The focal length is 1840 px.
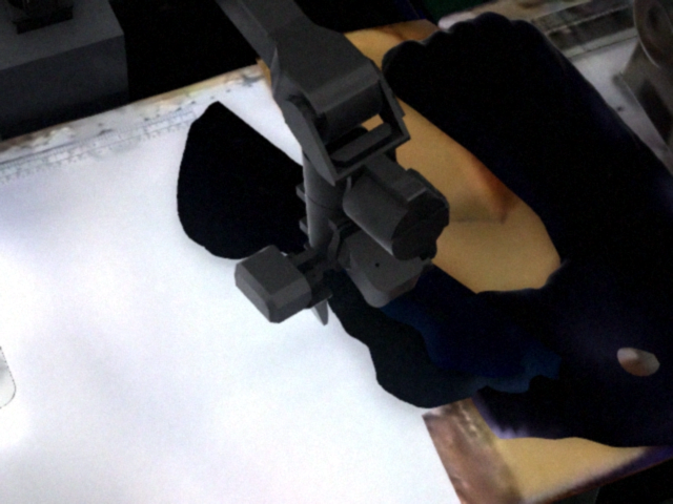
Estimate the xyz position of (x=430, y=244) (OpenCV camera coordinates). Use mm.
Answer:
(73, -6, 1434)

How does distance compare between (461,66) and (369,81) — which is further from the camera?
(461,66)

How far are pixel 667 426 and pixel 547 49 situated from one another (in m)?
0.418

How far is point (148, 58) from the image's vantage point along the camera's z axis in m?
2.275

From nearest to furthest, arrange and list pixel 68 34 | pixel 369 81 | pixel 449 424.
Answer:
1. pixel 369 81
2. pixel 449 424
3. pixel 68 34

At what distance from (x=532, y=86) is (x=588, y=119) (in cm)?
6.3

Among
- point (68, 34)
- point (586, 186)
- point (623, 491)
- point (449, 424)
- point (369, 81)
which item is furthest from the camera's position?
point (623, 491)

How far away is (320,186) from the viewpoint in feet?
4.777

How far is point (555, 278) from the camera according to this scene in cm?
166.4

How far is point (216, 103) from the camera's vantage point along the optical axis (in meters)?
1.790

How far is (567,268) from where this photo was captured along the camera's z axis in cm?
166.4

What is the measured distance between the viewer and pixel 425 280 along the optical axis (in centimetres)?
166.3

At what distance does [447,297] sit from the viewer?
64.89 inches

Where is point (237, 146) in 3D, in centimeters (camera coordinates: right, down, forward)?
(-9.4, -10.0, 175.0)

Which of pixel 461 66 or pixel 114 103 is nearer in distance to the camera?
pixel 461 66

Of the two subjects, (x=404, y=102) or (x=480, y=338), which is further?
(x=404, y=102)

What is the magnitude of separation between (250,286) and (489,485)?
273 millimetres

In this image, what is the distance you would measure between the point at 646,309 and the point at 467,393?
187mm

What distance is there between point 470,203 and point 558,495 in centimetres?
31.1

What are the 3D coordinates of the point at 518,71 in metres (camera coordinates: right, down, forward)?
(0.177, -0.175, 1.786)

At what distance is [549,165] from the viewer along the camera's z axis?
1719 millimetres

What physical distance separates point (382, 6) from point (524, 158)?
0.678 meters

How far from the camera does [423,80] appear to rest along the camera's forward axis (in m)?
1.779
